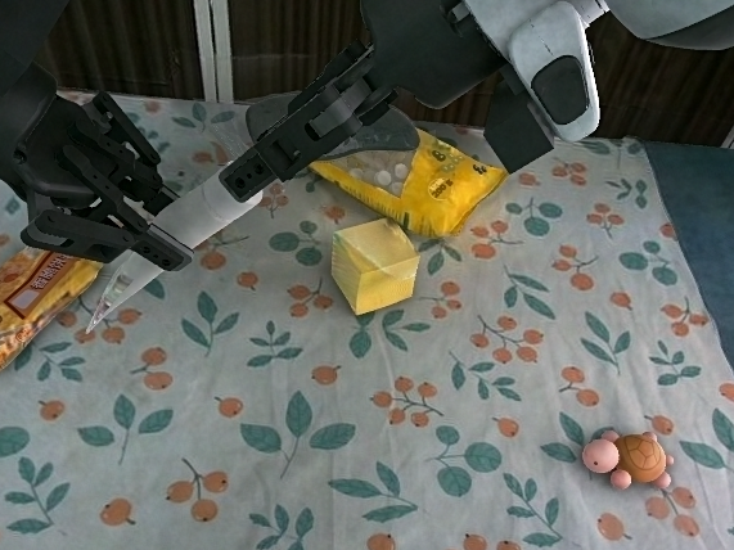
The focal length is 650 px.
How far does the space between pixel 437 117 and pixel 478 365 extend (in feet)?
2.231

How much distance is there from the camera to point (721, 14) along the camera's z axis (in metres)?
0.210

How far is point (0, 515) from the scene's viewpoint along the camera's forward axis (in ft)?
1.750

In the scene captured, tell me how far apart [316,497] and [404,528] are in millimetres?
81

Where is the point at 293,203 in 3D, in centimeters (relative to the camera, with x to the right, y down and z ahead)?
(-9.1, -8.8, 82.0)

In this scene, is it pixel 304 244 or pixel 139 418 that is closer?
pixel 139 418

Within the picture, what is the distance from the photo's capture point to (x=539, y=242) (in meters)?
0.814

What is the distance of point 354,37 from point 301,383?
636 mm

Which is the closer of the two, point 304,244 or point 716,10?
point 716,10

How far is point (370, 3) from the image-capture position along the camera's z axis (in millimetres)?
330

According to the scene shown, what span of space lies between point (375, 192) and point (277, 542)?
0.431m

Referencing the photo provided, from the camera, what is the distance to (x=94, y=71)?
101.3cm

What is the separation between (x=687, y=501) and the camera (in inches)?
23.52

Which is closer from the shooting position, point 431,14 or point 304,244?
point 431,14

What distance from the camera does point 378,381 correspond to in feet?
2.153

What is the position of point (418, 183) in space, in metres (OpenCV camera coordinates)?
(0.063, -0.111, 0.802)

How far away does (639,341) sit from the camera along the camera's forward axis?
2.369 feet
